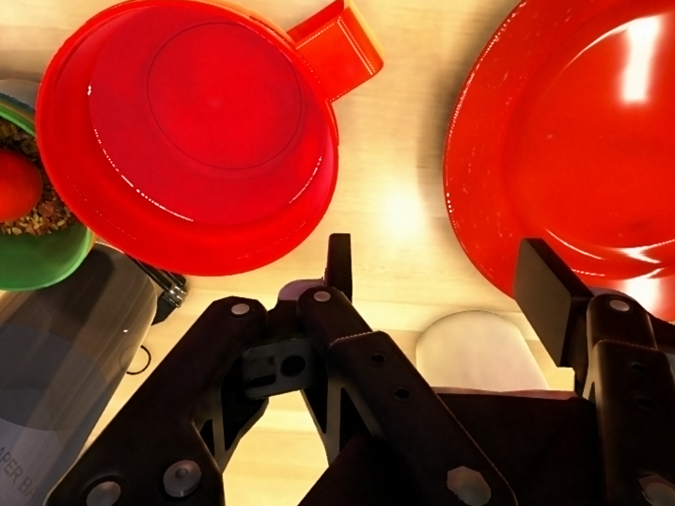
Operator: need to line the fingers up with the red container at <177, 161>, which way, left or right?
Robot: left
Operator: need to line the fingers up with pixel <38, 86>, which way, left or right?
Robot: left
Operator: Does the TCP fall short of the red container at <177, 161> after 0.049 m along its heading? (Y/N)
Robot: Y
